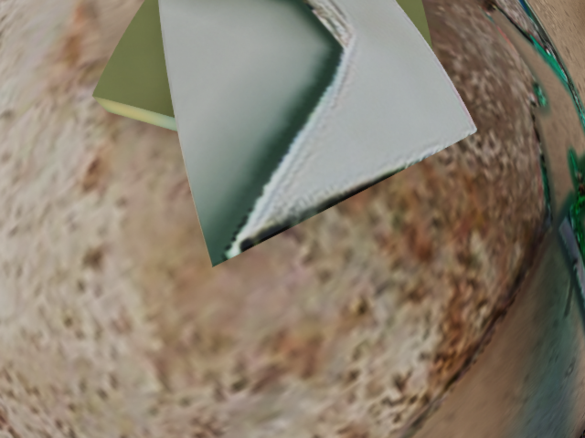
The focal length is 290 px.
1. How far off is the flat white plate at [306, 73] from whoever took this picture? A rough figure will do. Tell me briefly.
Looks like 3 inches.
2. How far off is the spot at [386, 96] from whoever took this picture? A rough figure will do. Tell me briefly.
Looks like 3 inches.
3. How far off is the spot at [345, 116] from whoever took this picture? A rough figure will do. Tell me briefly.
Looks like 3 inches.
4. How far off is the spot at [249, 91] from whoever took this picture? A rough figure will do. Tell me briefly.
Looks like 3 inches.
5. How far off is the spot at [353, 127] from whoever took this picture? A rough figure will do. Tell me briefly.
Looks like 3 inches.
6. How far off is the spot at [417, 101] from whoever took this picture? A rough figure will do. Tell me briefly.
Looks like 3 inches.
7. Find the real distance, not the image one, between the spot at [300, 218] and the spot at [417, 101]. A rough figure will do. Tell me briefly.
About 2 inches, straight-line.
